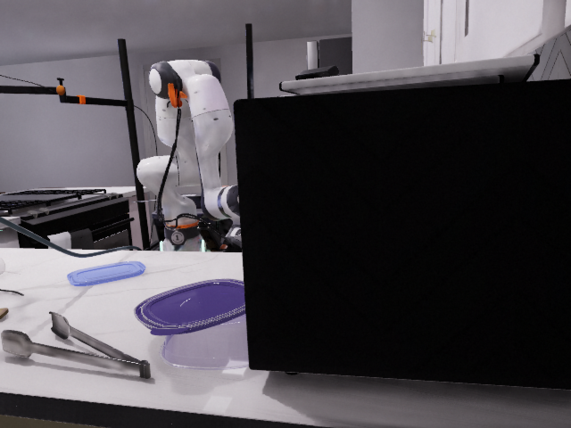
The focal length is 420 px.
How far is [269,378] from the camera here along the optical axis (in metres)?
0.510

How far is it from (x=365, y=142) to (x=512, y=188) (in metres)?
0.148

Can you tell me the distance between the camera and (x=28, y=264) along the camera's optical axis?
3.489 ft

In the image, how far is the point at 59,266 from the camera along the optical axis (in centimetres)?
103.6

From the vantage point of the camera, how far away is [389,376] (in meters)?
0.460

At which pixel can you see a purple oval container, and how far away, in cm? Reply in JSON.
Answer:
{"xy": [209, 312], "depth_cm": 57.1}

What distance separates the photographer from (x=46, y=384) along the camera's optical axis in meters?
0.516

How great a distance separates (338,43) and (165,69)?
57.90 inches

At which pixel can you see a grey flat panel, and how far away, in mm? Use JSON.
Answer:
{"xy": [514, 64], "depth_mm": 365}

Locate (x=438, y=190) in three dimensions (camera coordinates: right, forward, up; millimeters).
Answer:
(153, 417, 24)

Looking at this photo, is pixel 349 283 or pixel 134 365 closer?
pixel 349 283

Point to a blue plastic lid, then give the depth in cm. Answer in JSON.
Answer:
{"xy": [125, 270], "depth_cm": 94.5}

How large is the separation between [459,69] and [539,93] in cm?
7.7

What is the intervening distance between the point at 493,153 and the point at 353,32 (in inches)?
83.71

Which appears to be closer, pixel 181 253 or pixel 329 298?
pixel 329 298

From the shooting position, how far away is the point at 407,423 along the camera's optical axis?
0.421 meters

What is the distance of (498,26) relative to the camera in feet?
1.675

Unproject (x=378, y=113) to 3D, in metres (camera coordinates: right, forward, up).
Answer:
(0.092, 0.415, 0.100)

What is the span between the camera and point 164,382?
0.512 metres

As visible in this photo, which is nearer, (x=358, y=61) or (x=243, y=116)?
(x=243, y=116)
